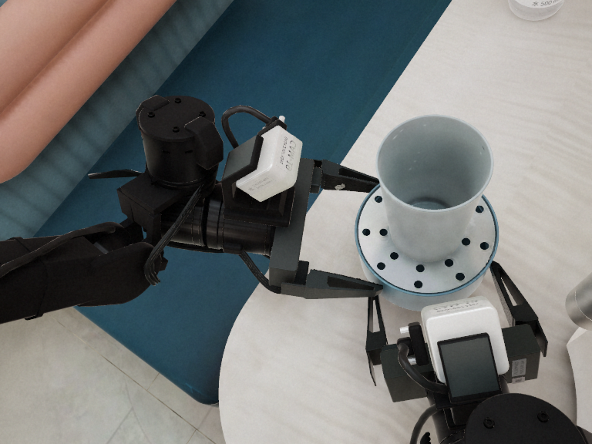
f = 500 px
The image puts the blue grey round drip tray located at (388, 290) at a depth of 0.42 meters.
The distance from the camera to the grey cup located at (438, 176) is 0.40 meters.
The estimated depth of the spot at pixel (147, 67) from the camera is 1.07 meters.
The depth of the spot at pixel (136, 175) is 0.45 meters.
